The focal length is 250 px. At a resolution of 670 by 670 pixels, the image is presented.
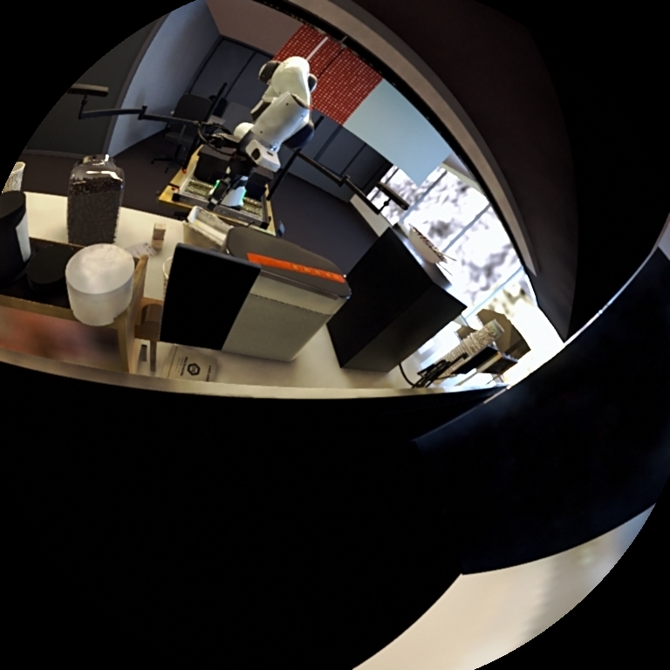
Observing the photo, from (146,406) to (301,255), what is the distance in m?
0.370

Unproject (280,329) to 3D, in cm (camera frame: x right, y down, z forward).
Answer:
(-10.3, -1.1, 46.4)

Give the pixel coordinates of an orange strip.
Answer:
[260, 258]

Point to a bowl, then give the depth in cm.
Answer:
(420,242), 57.0 cm

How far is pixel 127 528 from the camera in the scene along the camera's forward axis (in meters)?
0.557

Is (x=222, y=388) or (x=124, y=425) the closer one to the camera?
(x=222, y=388)

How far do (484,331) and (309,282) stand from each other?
2.277 feet

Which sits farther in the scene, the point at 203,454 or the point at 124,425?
the point at 203,454

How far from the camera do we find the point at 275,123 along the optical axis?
0.393 metres

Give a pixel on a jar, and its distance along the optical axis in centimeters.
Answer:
(103,184), 27.9 centimeters

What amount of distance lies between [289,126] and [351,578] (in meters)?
1.921

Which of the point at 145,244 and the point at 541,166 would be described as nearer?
the point at 541,166

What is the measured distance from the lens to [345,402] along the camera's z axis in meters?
0.469

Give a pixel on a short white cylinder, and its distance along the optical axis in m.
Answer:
(99, 275), 0.154 m

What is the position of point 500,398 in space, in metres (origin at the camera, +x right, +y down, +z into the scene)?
(1.203, 0.460, 1.504)

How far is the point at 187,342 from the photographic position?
210 millimetres

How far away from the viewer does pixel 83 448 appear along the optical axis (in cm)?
51.3

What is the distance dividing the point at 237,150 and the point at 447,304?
2.033 feet

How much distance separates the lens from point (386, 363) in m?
0.714

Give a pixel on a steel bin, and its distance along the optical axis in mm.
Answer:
(307,302), 425 mm

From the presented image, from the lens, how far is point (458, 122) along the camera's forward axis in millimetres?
261

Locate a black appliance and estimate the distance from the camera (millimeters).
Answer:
(385, 311), 566 millimeters

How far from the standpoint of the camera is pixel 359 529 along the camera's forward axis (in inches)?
47.01
